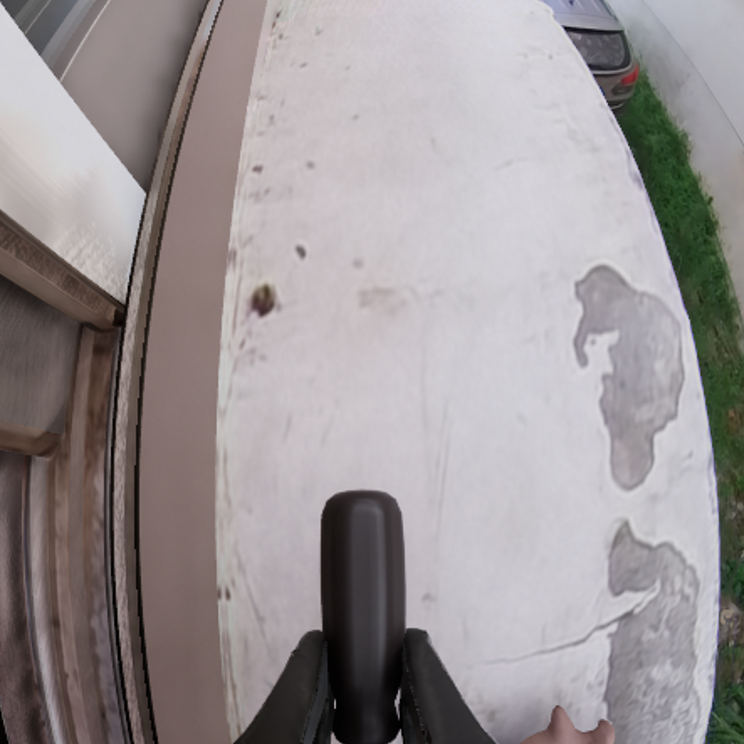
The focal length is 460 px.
### How far into the scene is the window track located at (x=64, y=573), counting from the camera? No need to be exact. Say it as you would aloud.
Four inches.

### Is the gripper currently to the right of the window track, so that it must move left?
Yes.

